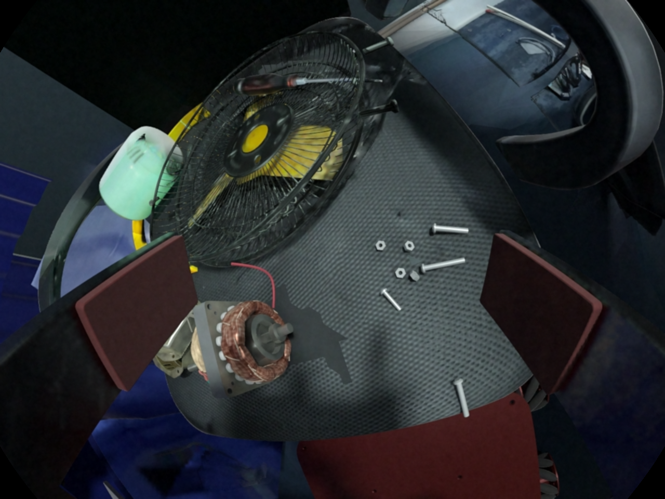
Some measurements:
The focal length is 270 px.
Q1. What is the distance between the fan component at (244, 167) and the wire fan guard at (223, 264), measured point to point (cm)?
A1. Roughly 10.6 centimeters

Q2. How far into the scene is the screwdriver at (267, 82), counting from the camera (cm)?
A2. Roughly 26.0 centimeters

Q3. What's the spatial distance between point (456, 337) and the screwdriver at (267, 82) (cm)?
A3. Roughly 32.1 centimeters

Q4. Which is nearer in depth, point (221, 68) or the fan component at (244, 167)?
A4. The fan component at (244, 167)

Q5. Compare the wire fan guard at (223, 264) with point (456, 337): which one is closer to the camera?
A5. Point (456, 337)

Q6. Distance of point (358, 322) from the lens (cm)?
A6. Roughly 21.8 centimeters

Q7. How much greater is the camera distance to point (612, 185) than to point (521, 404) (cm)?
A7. Roughly 16.9 centimeters

